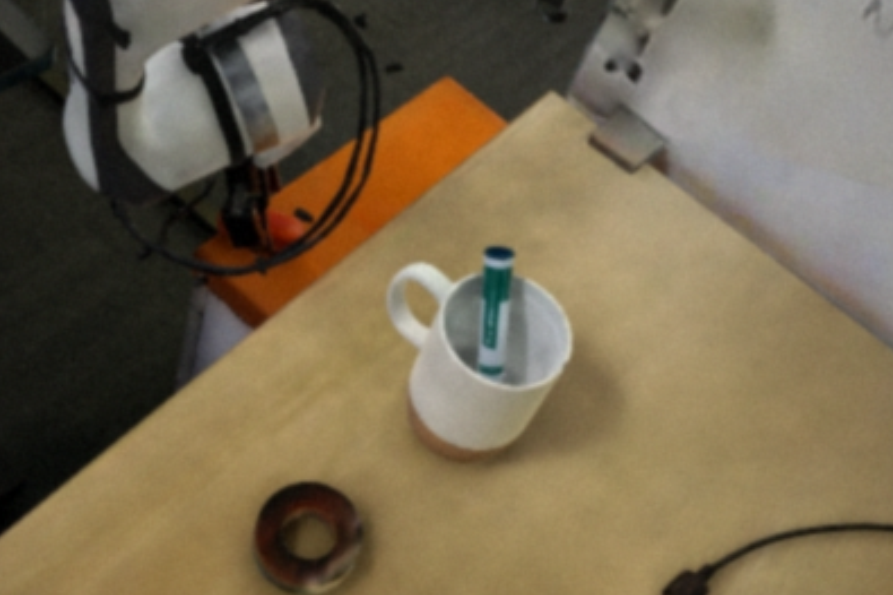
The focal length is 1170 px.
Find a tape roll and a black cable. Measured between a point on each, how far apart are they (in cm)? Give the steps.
Tape roll: pixel (313, 505), depth ≈ 72.6 cm
Black cable: pixel (686, 587), depth ≈ 77.3 cm
Gap across the image ≈ 24.9 cm
Depth gap = 77.3 - 72.6 = 4.7 cm
Distance = sqrt(gap across the image^2 + depth gap^2) = sqrt(24.9^2 + 4.7^2) = 25.3 cm
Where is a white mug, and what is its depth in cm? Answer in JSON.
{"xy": [480, 428], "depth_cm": 74.6}
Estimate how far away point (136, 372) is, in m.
1.614
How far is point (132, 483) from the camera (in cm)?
72.0
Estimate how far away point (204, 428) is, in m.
0.756
